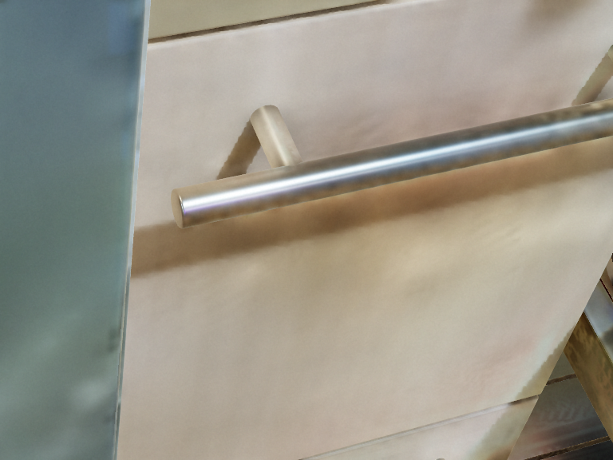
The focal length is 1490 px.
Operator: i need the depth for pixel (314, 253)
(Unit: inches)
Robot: 20.9
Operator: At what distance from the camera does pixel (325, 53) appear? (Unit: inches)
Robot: 17.4
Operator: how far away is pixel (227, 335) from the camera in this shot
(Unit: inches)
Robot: 21.8
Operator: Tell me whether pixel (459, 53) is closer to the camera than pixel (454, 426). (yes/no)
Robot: Yes.
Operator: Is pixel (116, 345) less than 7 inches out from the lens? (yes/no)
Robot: No.
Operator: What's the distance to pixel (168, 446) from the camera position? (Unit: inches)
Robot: 24.0
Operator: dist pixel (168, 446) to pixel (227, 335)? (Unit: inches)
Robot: 3.1
